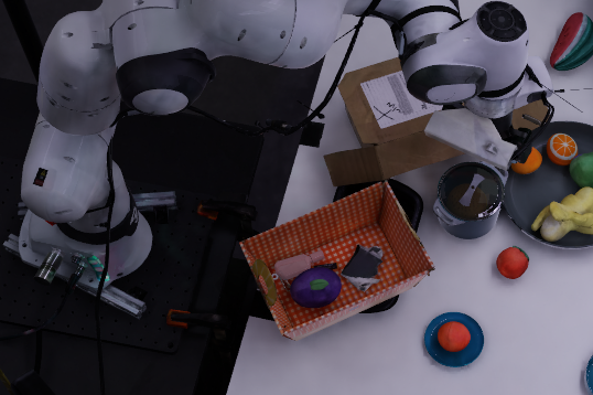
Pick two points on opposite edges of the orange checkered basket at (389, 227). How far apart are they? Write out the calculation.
Real span ≈ 26.8 cm
Edge pixels: (261, 293), (412, 224)
Span in the image = √((412 - 261)² + (293 - 224)²) = 166 px
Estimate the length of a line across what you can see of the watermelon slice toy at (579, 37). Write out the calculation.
Real span ≈ 10.6 cm
Edge pixels: (565, 70), (588, 17)
Span in the image = √((588 - 565)² + (70 - 17)²) = 58 px
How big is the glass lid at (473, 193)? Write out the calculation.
Real span ≈ 11.2 cm
Edge pixels: (448, 168), (493, 214)
Span in the image = √((493 - 448)² + (214 - 168)²) = 64 px
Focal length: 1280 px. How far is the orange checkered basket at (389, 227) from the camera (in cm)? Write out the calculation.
Depth = focal length · real span / span in the image = 1280 · 26.8 / 166 = 206.7 cm
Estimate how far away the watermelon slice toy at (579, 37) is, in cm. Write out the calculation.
Depth = focal length · real span / span in the image = 1280 · 10.6 / 58 = 233.9 cm
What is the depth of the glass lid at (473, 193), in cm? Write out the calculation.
Depth = focal length · real span / span in the image = 1280 · 11.2 / 64 = 224.0 cm
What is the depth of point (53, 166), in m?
1.806
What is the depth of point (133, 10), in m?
1.579
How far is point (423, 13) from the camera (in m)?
1.760
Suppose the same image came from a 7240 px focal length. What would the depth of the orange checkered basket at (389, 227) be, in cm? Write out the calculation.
Depth = focal length · real span / span in the image = 7240 · 26.8 / 166 = 1168.9 cm
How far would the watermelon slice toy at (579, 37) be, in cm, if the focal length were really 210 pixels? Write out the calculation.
Depth = focal length · real span / span in the image = 210 · 10.6 / 58 = 38.4 cm
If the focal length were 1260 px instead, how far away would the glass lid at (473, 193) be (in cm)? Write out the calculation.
Depth = focal length · real span / span in the image = 1260 · 11.2 / 64 = 220.5 cm
